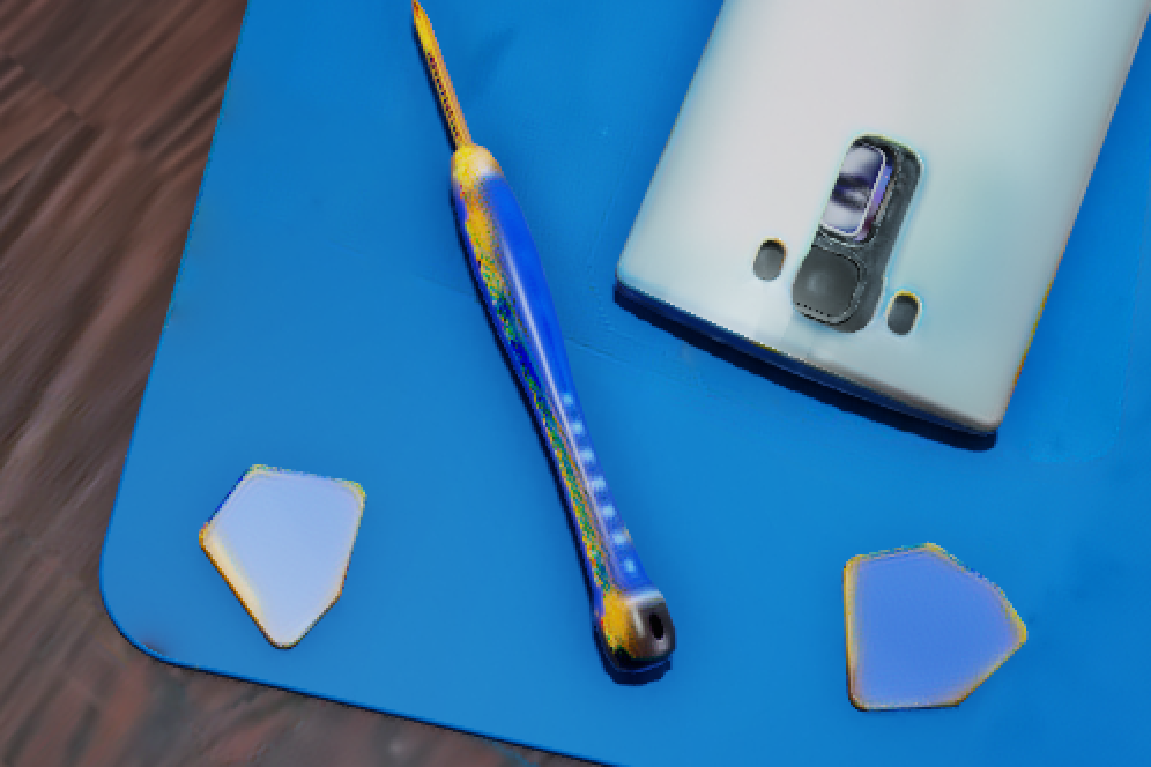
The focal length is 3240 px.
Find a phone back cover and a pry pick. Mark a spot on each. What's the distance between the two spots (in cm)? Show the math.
Phone back cover: at (999, 86), depth: about 55.6 cm
Pry pick: at (296, 576), depth: about 52.8 cm
Difference across the image: about 14.5 cm
Depth difference = 55.6 - 52.8 = 2.8 cm
Total distance = sqrt(difference across the image^2 + depth difference^2) = sqrt(14.5^2 + 2.8^2) = 14.8 cm
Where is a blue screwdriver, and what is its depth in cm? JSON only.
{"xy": [486, 195], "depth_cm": 54.1}
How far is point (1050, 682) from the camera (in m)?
0.54
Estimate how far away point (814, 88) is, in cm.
55.2
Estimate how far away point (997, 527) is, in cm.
54.8
